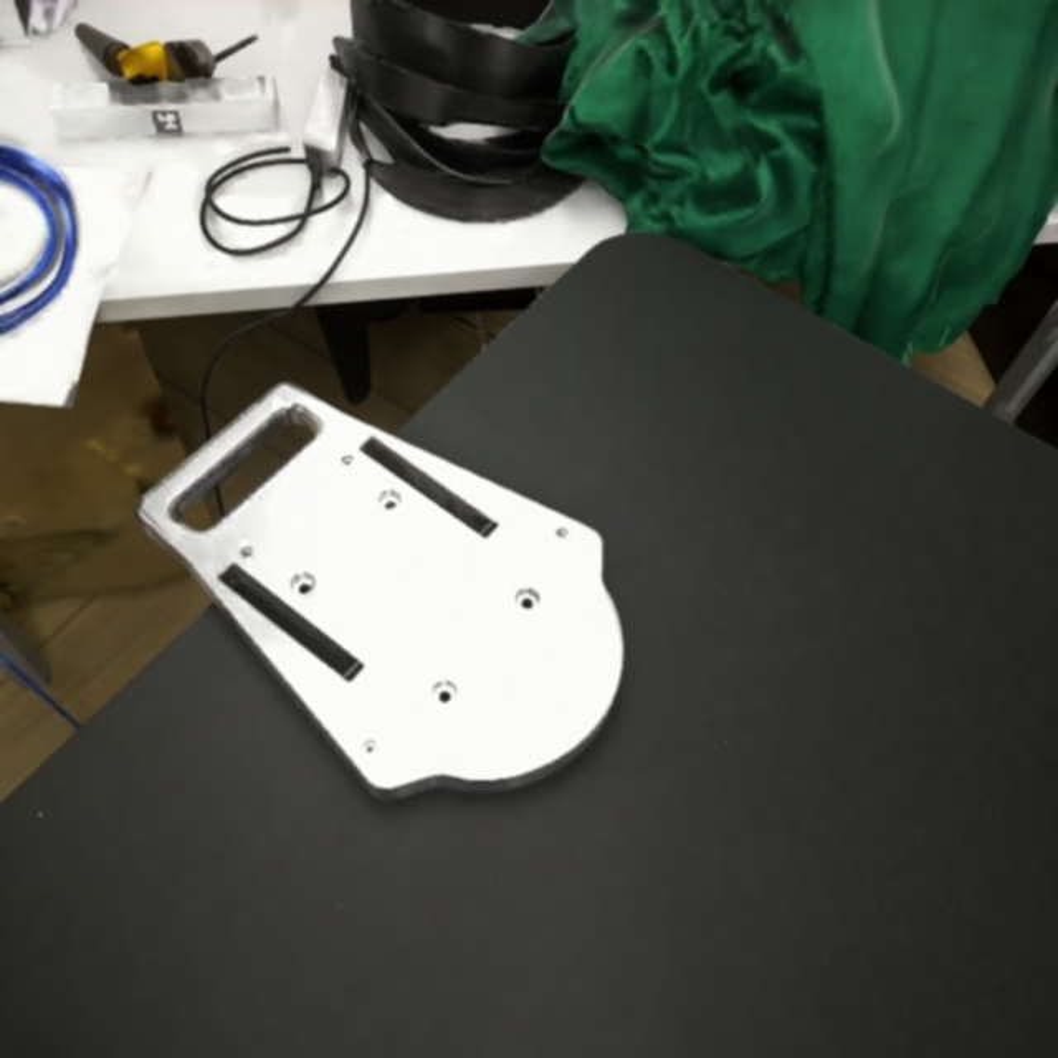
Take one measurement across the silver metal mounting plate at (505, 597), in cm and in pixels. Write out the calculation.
Physical size ≈ 16.9 cm
Edges: (286, 690), (514, 492)
Size in the image = √((514 - 286)² + (690 - 492)²) = 302 px
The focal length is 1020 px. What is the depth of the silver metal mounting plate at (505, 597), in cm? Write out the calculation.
Depth = focal length × physical size / size in the image = 1020 × 16.9 / 302 = 57.1 cm
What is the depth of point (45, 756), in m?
1.28
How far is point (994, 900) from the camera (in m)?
0.51
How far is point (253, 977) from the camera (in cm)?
47.2
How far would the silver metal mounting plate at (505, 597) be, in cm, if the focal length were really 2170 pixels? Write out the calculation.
Depth = focal length × physical size / size in the image = 2170 × 16.9 / 302 = 121.4 cm
